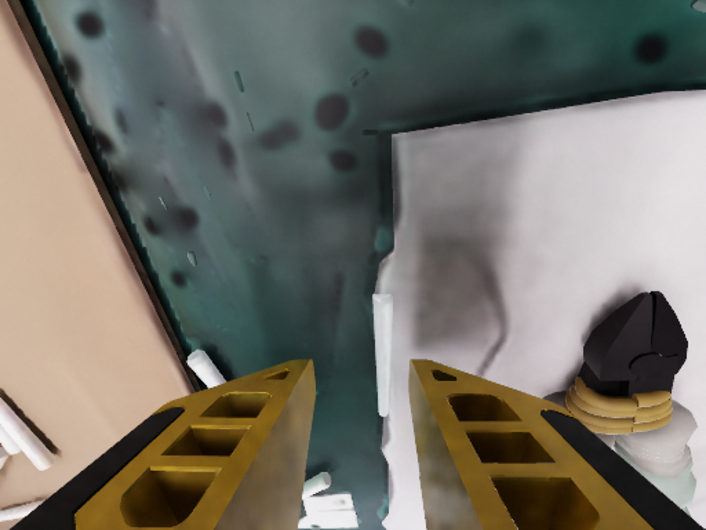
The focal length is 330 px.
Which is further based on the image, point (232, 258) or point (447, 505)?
point (232, 258)

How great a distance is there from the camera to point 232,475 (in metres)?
0.048

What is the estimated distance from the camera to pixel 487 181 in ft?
0.253

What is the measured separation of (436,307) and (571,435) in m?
0.044

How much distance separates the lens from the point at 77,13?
68mm

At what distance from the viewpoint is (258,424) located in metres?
0.061

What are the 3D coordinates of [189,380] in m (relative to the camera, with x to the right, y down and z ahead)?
(-0.054, 0.038, 0.111)

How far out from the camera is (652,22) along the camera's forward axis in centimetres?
6.5

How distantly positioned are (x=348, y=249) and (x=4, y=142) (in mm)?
83

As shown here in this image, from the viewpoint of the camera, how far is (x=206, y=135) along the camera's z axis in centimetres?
7.9

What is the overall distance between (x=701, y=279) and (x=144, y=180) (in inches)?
5.76

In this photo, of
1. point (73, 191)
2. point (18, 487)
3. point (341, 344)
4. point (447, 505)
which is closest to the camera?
point (447, 505)

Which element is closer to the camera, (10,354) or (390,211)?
(390,211)

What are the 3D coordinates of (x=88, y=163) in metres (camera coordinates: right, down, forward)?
(-0.062, -0.024, 0.078)

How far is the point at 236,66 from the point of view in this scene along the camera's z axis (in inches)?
2.82

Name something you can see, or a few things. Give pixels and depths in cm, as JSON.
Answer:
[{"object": "white tapered stick", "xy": [385, 327], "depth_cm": 9.6}]

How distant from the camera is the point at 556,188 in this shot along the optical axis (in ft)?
0.254
